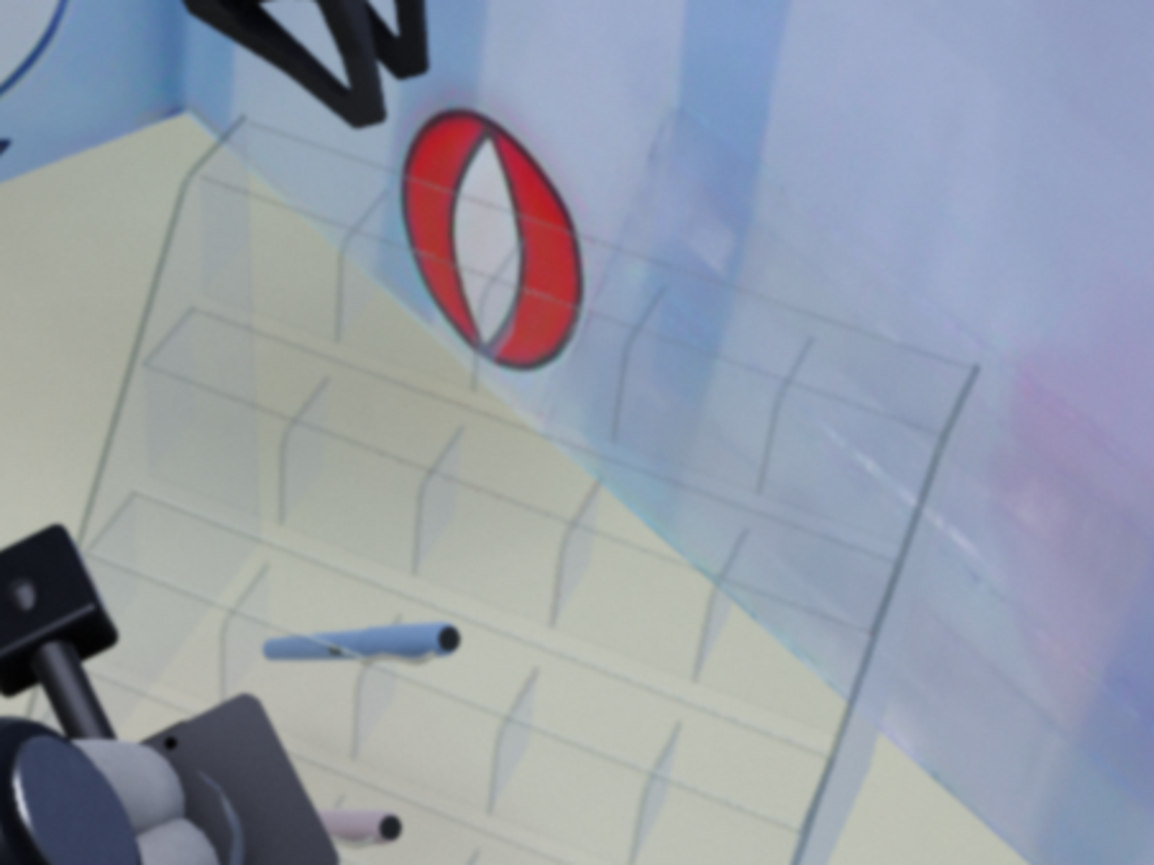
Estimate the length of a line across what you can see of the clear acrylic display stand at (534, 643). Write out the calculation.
Actual size ~ 33.5 cm
Endpoints: (89, 493), (872, 757)
Size in pixels = sqrt((872 - 89)**2 + (757 - 493)**2) = 826 px
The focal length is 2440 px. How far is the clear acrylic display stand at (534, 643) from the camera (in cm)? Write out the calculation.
Distance = focal length * actual size / size in pixels = 2440 * 33.5 / 826 = 99.0 cm
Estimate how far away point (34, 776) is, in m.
0.592
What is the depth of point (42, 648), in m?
0.762
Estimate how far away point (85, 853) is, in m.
0.595
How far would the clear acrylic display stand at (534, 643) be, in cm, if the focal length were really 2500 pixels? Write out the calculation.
Distance = focal length * actual size / size in pixels = 2500 * 33.5 / 826 = 101.4 cm
